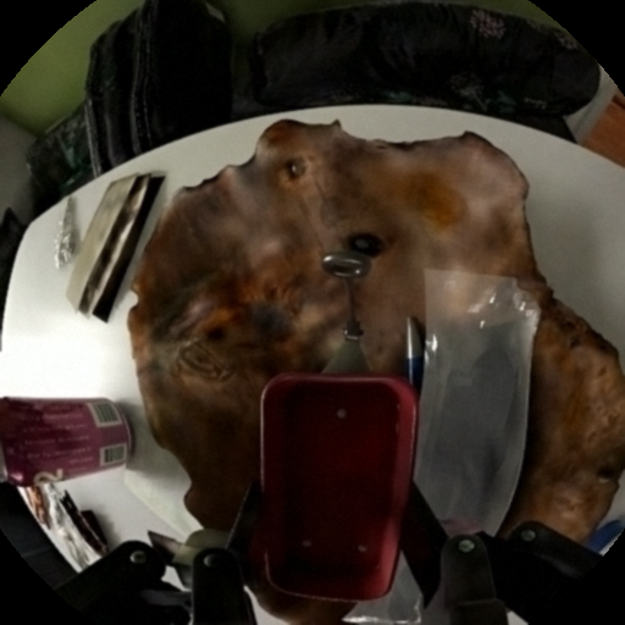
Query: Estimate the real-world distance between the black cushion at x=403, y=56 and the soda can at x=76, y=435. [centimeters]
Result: approx. 73.8 centimeters
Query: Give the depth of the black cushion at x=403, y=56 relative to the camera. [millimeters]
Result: approx. 330 millimeters
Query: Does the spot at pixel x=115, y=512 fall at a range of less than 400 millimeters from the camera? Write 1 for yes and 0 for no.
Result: 1
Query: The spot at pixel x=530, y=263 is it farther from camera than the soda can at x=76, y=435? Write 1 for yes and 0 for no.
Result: 0
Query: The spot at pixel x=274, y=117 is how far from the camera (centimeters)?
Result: approx. 19.4 centimeters
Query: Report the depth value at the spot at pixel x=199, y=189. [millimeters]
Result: approx. 121 millimeters
